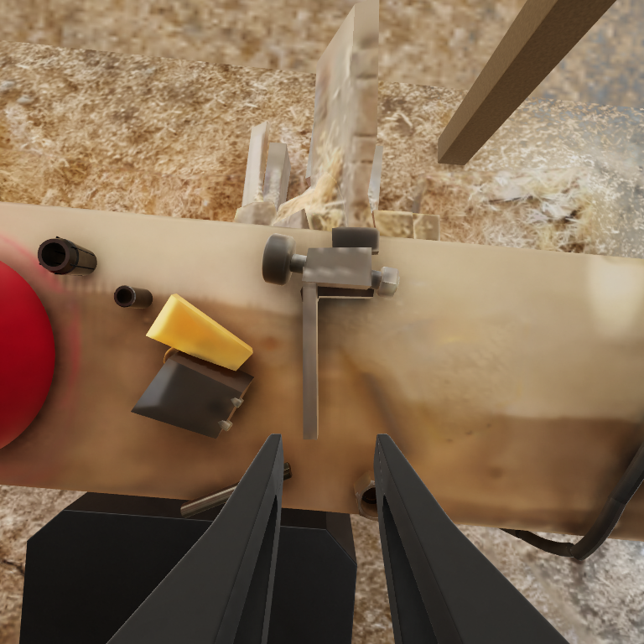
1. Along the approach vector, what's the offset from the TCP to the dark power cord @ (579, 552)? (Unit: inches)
0.5 in
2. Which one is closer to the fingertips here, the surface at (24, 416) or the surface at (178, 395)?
The surface at (178, 395)
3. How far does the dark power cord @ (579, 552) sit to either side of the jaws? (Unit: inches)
4.7 in to the right
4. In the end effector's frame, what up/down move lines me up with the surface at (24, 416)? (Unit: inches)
1.2 in down
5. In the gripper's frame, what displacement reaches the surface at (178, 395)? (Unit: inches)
2.4 in to the left / 0.6 in down / 1.5 in forward
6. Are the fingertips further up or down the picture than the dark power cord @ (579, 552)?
Up
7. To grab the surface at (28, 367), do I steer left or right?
Left
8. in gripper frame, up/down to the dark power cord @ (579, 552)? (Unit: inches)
3.6 in down
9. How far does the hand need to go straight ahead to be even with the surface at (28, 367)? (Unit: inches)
1.8 in
